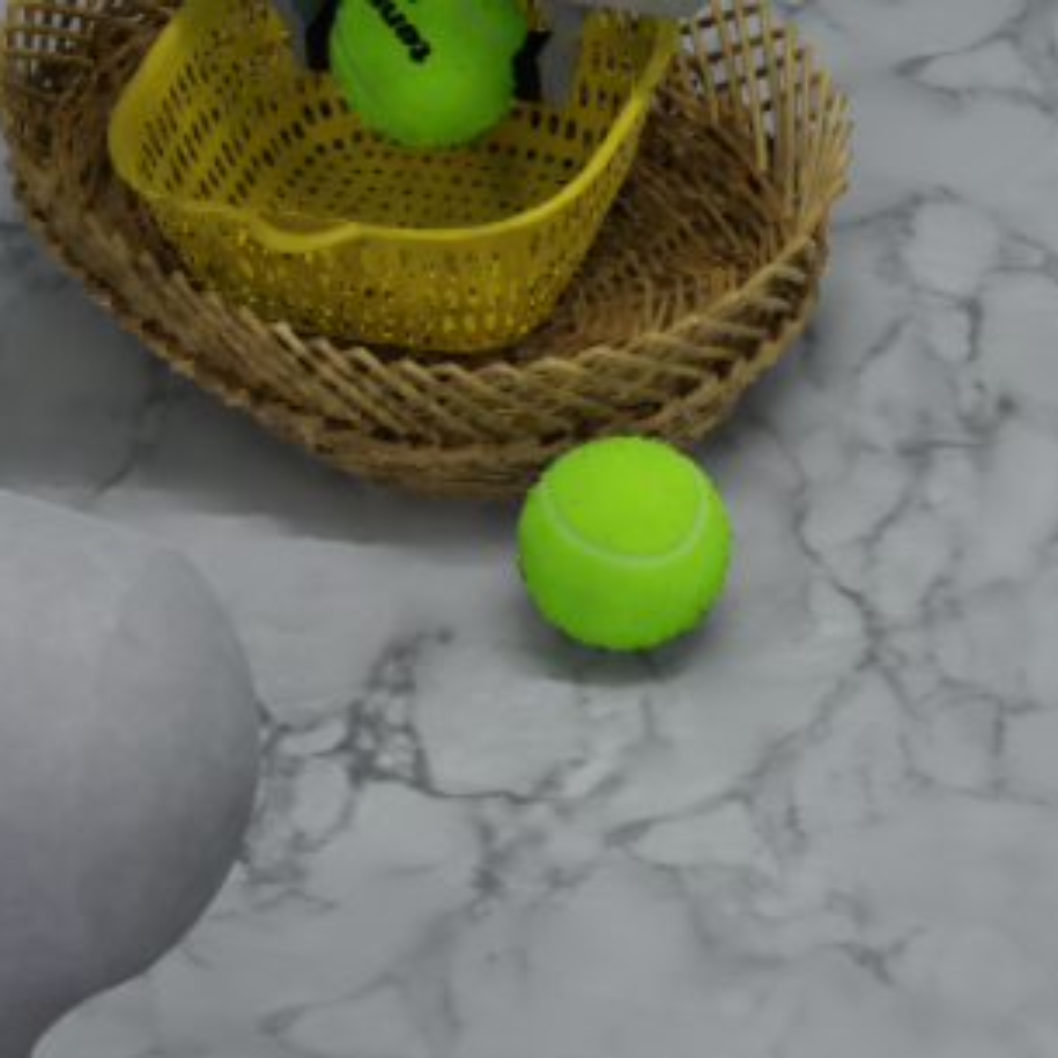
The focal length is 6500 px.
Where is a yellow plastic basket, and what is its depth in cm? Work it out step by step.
Pixel: (511, 275)
Edge pixels: (118, 170), (620, 180)
Size in pixels = √((620 - 118)² + (180 - 170)²) = 502 px
True size ≈ 15.4 cm
Depth = focal length × true size / size in pixels = 6500 × 15.4 / 502 = 199.4 cm
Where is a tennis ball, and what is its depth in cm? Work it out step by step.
Pixel: (601, 563)
Edge pixels: (517, 542), (731, 542)
Size in pixels = 731 - 517 = 214 px
True size ≈ 6.3 cm
Depth = focal length × true size / size in pixels = 6500 × 6.3 / 214 = 191.4 cm
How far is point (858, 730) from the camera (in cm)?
188.2
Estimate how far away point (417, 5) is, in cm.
200.7
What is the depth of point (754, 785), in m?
1.868
